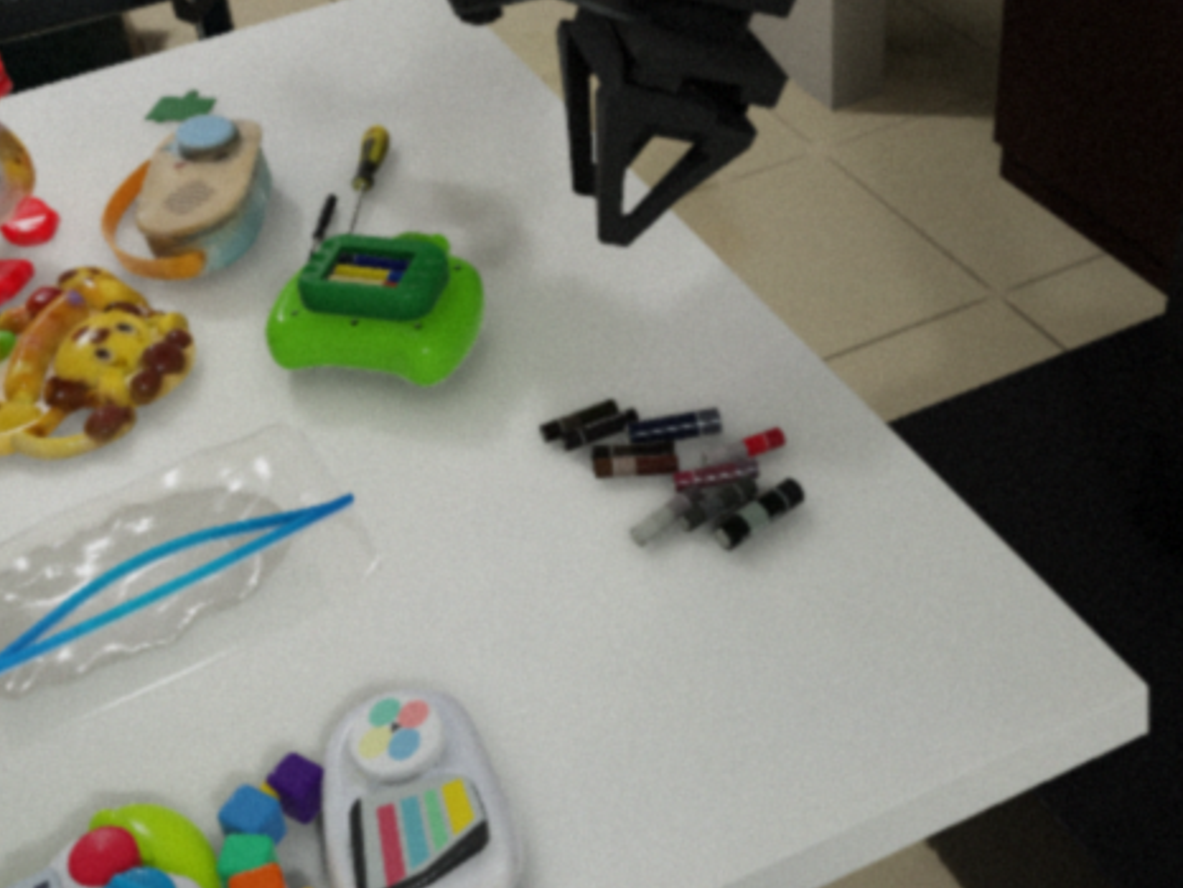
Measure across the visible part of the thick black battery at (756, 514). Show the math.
Real size ≈ 5.1 cm
Opposite edges: (717, 541), (801, 486)
Size in pixels = √((801 - 717)² + (541 - 486)²) = 100 px
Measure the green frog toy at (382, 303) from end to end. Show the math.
Real size ≈ 12.1 cm
Opposite edges: (280, 290), (483, 317)
Size in pixels = √((483 - 280)² + (317 - 290)²) = 205 px
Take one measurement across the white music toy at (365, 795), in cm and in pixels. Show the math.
Real size ≈ 11.4 cm
Opposite edges: (232, 795), (506, 795)
Size in pixels = 506 - 232 = 274 px
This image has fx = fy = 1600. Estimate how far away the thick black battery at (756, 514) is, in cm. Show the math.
Distance = focal length · real size / size in pixels = 1600 · 5.1 / 100 = 81.6 cm
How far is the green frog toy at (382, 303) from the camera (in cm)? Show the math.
Distance = focal length · real size / size in pixels = 1600 · 12.1 / 205 = 94.4 cm
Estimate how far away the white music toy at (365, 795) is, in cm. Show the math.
Distance = focal length · real size / size in pixels = 1600 · 11.4 / 274 = 66.6 cm
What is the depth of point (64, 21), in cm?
133.7
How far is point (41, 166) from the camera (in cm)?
115.9
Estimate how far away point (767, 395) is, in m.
0.86
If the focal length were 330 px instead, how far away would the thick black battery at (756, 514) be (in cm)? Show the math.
Distance = focal length · real size / size in pixels = 330 · 5.1 / 100 = 16.8 cm
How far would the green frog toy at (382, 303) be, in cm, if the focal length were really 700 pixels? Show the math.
Distance = focal length · real size / size in pixels = 700 · 12.1 / 205 = 41.3 cm
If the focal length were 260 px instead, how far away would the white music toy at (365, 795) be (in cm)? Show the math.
Distance = focal length · real size / size in pixels = 260 · 11.4 / 274 = 10.8 cm
